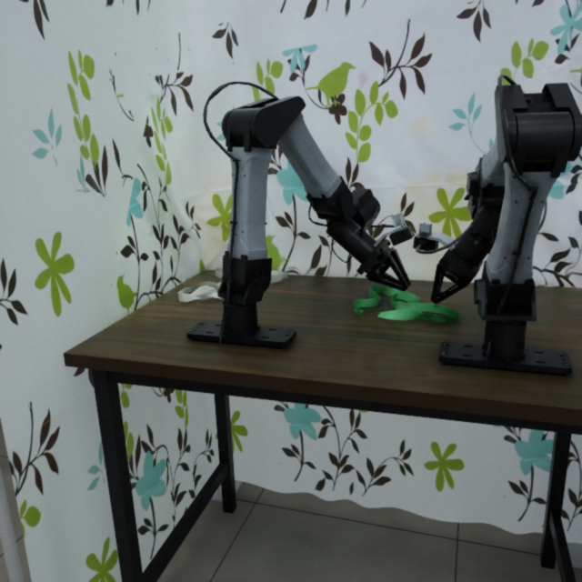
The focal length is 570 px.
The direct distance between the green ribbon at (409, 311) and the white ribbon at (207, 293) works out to 0.453 m.
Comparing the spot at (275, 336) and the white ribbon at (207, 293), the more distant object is the white ribbon at (207, 293).
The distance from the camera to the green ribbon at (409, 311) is 1.135 m.
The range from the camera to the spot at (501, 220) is 0.838 m.
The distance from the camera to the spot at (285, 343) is 1.009 m.
